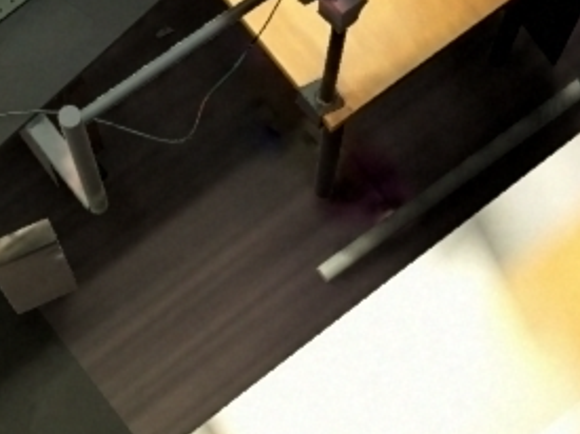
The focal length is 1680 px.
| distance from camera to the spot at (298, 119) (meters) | 3.5 |
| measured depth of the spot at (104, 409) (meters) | 3.4 |
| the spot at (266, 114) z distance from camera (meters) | 3.5 |
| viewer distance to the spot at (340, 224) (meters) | 3.5 |
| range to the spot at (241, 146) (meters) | 3.5 |
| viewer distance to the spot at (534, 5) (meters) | 3.5 |
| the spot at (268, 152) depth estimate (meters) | 3.5 |
